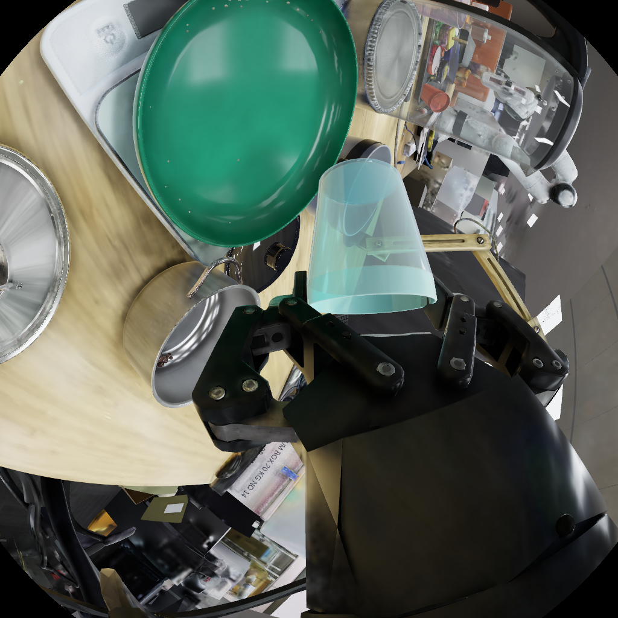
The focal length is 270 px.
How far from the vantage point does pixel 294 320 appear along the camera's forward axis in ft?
0.349

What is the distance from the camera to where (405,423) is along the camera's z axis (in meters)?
0.044

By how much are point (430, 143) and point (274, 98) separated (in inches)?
36.29

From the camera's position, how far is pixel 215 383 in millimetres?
76

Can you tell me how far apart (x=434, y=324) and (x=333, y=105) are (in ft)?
0.639

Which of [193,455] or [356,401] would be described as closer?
[356,401]

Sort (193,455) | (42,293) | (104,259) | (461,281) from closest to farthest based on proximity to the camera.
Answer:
1. (42,293)
2. (104,259)
3. (193,455)
4. (461,281)

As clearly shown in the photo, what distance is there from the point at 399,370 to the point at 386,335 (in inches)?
1.15

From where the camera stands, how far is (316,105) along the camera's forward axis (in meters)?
0.175

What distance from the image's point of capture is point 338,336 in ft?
0.289

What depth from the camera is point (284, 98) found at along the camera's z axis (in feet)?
0.476

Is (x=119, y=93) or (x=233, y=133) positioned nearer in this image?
(x=119, y=93)

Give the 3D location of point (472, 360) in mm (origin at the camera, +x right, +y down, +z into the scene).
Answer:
(54, 17, 75)

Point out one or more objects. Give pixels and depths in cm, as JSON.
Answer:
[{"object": "green plate", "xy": [242, 117], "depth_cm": 13.2}, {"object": "translucent turquoise cup", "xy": [367, 228], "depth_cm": 12.1}]

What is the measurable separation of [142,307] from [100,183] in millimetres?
87

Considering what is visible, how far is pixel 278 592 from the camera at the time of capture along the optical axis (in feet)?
0.241

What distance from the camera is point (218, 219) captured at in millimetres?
166

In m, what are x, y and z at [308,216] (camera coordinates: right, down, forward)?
(-0.001, -0.121, 0.333)
